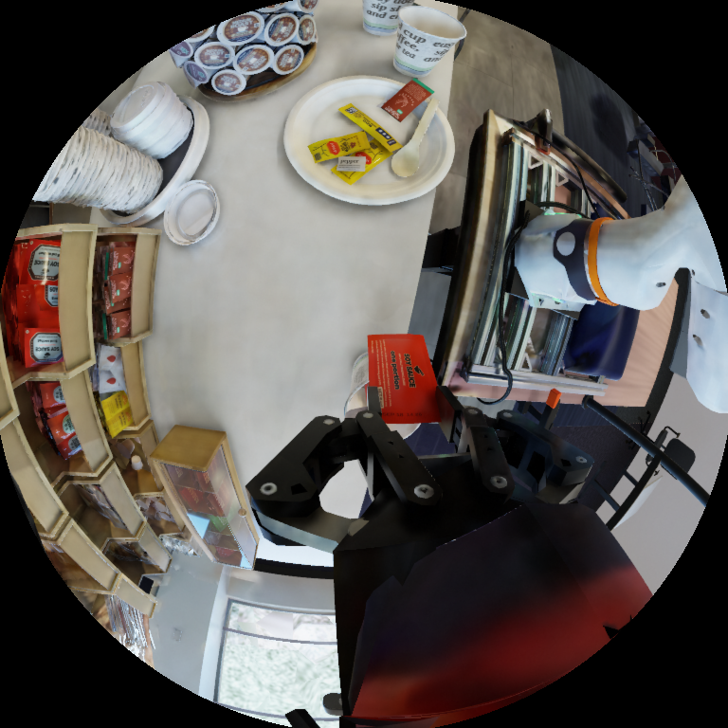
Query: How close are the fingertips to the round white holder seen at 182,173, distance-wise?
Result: roughly 39 cm
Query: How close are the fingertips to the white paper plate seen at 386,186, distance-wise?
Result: roughly 27 cm
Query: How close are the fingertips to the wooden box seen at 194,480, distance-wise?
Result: roughly 35 cm
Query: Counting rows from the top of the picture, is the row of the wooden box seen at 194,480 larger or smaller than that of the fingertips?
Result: larger
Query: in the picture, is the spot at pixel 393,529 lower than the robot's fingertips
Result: yes
